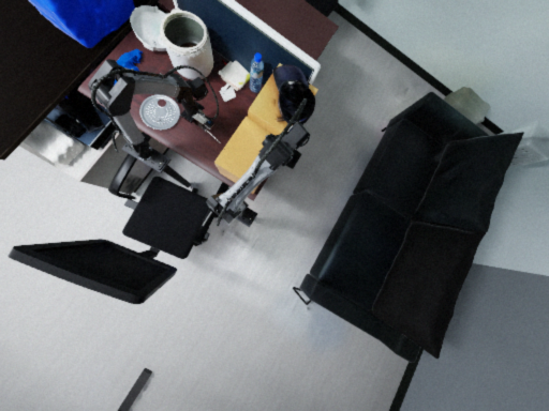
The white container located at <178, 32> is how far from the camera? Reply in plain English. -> In camera coordinates, the white container located at <178, 32> has a depth of 94.9 cm.
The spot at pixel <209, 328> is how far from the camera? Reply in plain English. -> In camera coordinates, the spot at pixel <209, 328> has a depth of 161.5 cm.
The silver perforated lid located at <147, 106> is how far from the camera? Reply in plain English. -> In camera coordinates, the silver perforated lid located at <147, 106> has a depth of 99.2 cm.
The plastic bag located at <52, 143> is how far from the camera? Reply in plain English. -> In camera coordinates, the plastic bag located at <52, 143> has a depth of 97.9 cm.
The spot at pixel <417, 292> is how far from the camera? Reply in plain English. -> In camera coordinates, the spot at pixel <417, 292> has a depth of 121.8 cm.
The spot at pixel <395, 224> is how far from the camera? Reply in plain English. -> In camera coordinates, the spot at pixel <395, 224> has a depth of 155.2 cm.
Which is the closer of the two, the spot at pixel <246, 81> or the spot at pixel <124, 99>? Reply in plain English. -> Between the spot at pixel <246, 81> and the spot at pixel <124, 99>, the lens is nearest to the spot at pixel <124, 99>.
